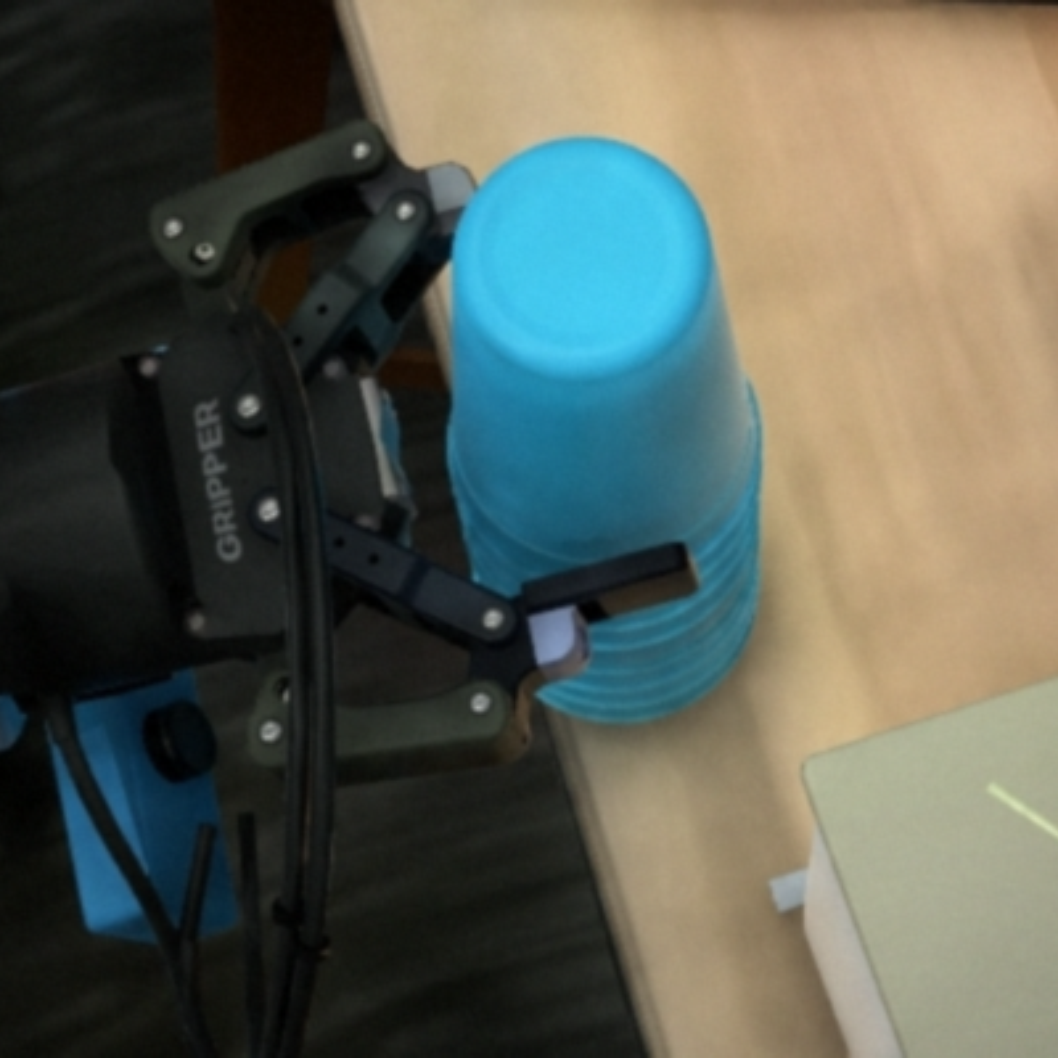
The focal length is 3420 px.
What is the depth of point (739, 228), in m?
0.957
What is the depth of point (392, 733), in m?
0.750
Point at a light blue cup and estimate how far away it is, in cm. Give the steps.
Pixel: (599, 427)
Edges: (452, 367), (735, 340)
Apparent size = sqrt((735 - 452)^2 + (367 - 340)^2) = 284 px
Real size ≈ 6.1 cm
Depth = focal length * real size / apparent size = 3420 * 6.1 / 284 = 73.5 cm
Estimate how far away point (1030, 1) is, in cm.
97.1
